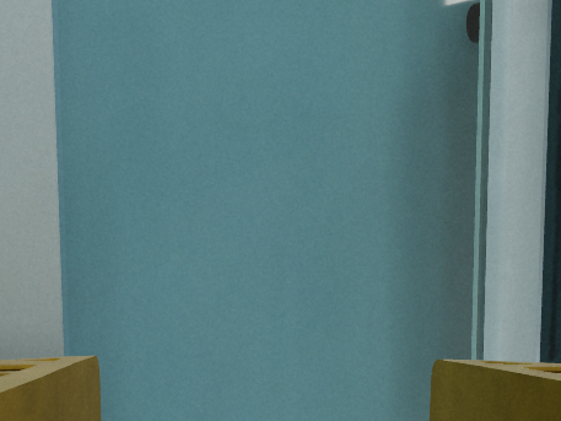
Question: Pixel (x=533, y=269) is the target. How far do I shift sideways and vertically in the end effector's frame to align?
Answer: 10.5cm to the right / 2.3cm down

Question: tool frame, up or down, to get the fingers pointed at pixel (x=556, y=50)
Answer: up

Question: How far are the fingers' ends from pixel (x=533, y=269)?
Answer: 18.2cm

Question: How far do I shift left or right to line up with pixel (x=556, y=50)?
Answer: 11.3cm to the right

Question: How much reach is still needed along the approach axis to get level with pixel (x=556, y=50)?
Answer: 15.6cm

